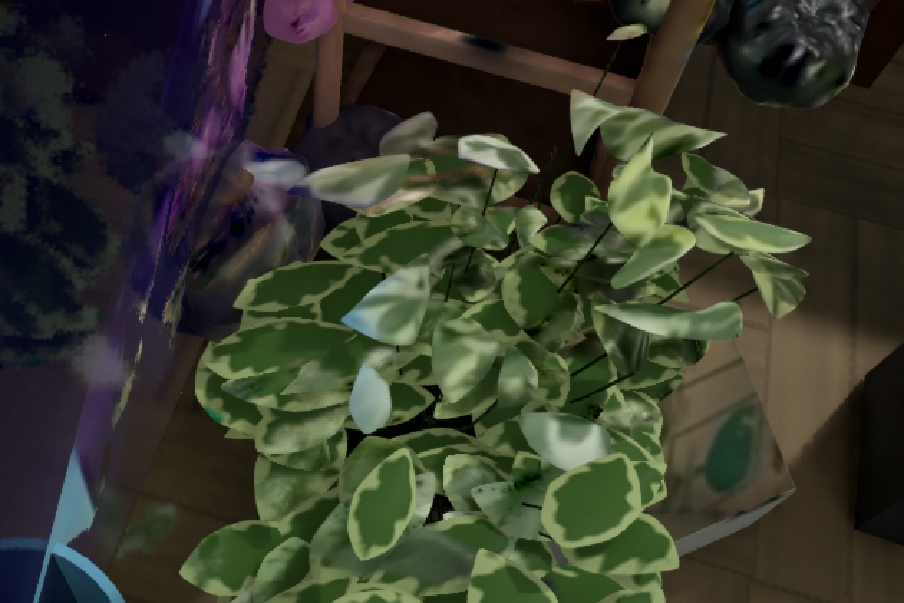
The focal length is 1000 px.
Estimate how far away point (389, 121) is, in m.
0.68
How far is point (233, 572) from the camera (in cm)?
46.6
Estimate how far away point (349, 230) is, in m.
0.56
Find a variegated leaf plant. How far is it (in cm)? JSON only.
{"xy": [454, 369], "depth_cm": 45.0}
